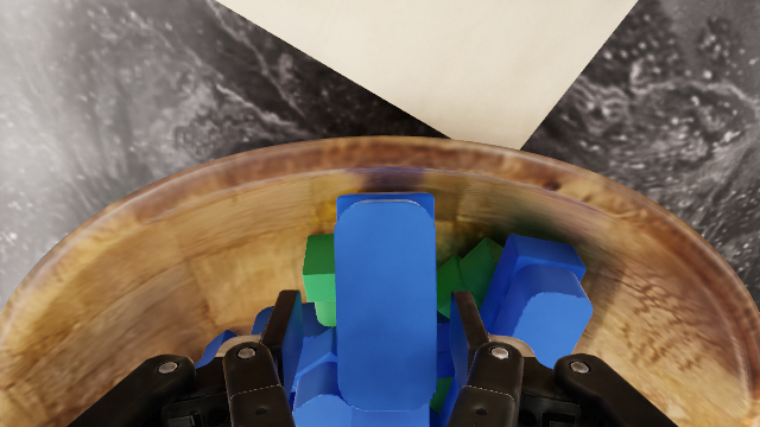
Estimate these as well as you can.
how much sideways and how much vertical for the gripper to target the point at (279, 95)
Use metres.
left 0.045 m, up 0.070 m
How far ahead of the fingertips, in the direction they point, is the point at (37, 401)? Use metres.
0.022 m
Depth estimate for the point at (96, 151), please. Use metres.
0.243 m
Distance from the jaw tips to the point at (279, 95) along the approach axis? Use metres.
0.076 m
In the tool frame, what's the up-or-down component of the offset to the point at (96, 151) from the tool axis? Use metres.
up 0.043 m
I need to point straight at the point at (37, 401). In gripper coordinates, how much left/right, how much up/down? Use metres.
left 0.148 m, down 0.056 m
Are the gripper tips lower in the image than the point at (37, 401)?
no
